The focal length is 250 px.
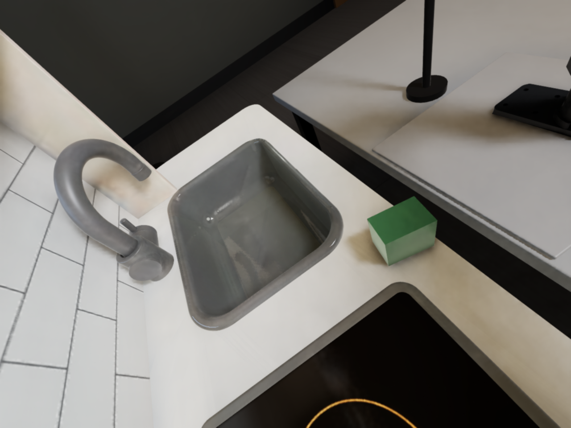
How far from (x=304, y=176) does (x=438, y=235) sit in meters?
0.635

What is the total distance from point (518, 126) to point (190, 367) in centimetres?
51.5

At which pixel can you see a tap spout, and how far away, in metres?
(63, 186), 0.218 metres

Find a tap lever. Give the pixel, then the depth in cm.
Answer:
[130,226], 28.9 cm

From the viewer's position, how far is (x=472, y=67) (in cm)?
47.7

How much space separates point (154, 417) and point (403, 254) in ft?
0.786

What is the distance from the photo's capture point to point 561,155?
0.313 metres

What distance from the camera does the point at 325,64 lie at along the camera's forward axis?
71.6cm

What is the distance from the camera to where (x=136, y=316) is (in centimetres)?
25.7

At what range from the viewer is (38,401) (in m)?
0.147

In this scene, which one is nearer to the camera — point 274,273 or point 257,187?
point 274,273

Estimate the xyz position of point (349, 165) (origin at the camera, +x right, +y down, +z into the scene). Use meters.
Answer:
(0.273, -0.207, 1.053)

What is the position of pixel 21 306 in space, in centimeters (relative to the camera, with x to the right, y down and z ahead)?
(-18.1, 6.3, 17.0)

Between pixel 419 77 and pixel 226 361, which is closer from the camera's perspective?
pixel 226 361

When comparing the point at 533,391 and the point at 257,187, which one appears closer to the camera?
the point at 533,391

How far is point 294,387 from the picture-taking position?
17.4 centimetres

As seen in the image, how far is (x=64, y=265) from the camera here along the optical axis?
0.721 ft

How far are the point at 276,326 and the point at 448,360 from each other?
0.121 m

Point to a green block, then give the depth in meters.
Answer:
[389,227], 0.180 meters

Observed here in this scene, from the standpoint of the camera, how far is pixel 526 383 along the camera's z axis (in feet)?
0.447
